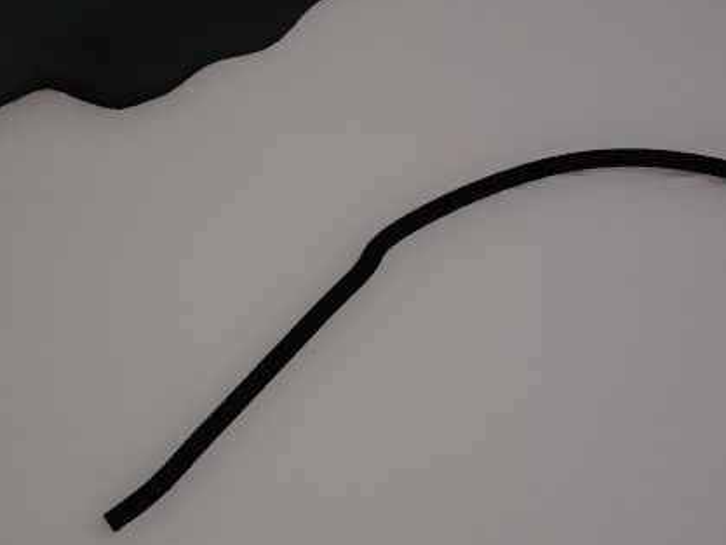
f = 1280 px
Tell me the distance between the camera and point (108, 9). Use m. Format: JSON Answer: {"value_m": 0.222}
Point (108, 9) to point (159, 86), how far, in m? Format: JSON Answer: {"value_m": 0.016}
Let me know the depth of point (122, 98). Use m. Format: JSON Answer: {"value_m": 0.220}
Say the depth of point (159, 86). Use m. Format: JSON Answer: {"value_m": 0.221}
distance from camera to point (28, 6), in m? Format: JSON Answer: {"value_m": 0.220}
Need depth of point (220, 417) from the camera. Use m. Format: JSON Answer: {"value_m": 0.199}
Estimate the distance from the camera to point (235, 408). Use m. Format: JSON Answer: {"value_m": 0.200}
Tell me how far into the scene point (161, 63) sits, measured from the camera. Use m. Format: JSON Answer: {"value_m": 0.221}
